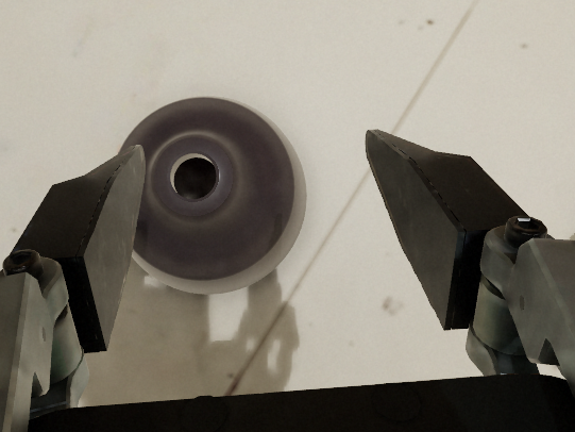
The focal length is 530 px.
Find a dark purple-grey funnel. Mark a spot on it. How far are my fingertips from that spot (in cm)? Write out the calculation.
Where the fingertips would meet: pixel (254, 144), depth ≈ 14.2 cm
Dark purple-grey funnel: pixel (167, 247), depth ≈ 24.1 cm
Ahead = object depth − fingertip depth = 24.1 − 14.2 = 9.9 cm
Right of the fingertips ≈ -3.6 cm
Down from the fingertips ≈ 4.0 cm
Distance = √(ahead² + right² + down²) = √(9.9² + (-3.6)² + 4.0²) = 11.3 cm
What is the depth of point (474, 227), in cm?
8.3
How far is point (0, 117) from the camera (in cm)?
30.9
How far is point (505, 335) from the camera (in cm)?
7.8
